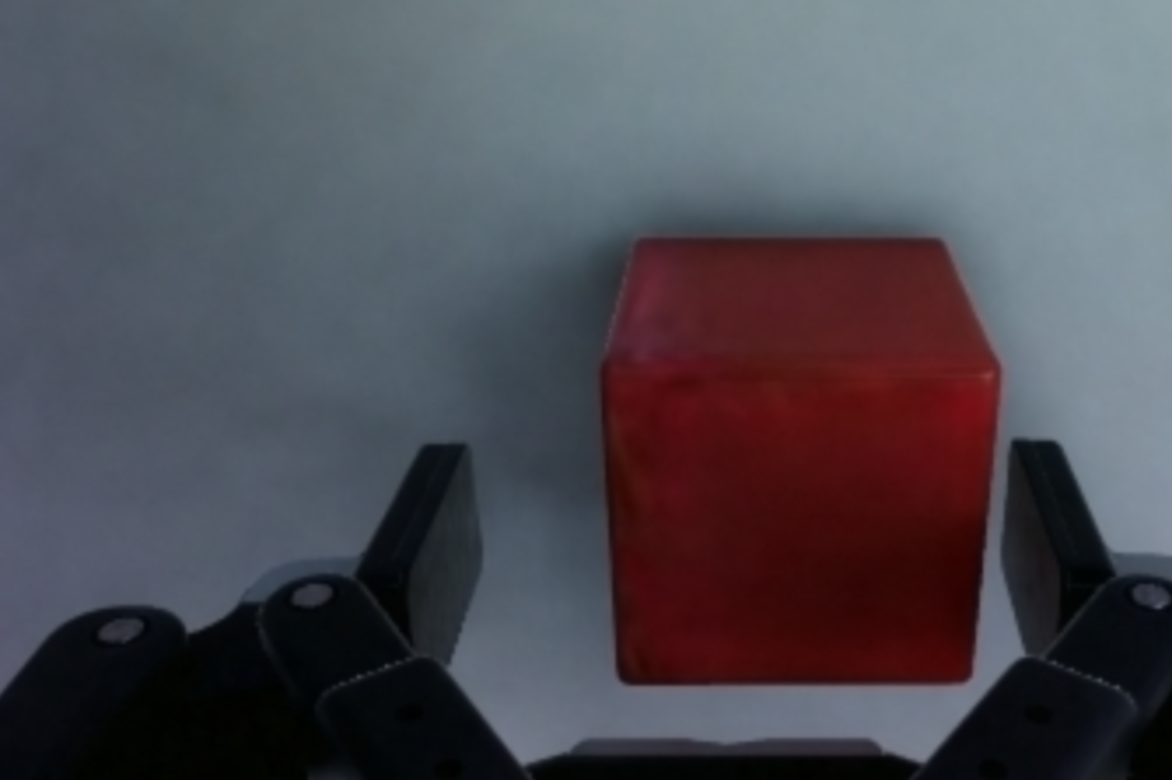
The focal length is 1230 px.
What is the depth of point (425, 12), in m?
0.179
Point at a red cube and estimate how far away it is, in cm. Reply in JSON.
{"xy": [865, 445], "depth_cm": 15.4}
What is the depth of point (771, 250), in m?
0.187
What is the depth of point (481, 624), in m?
0.226
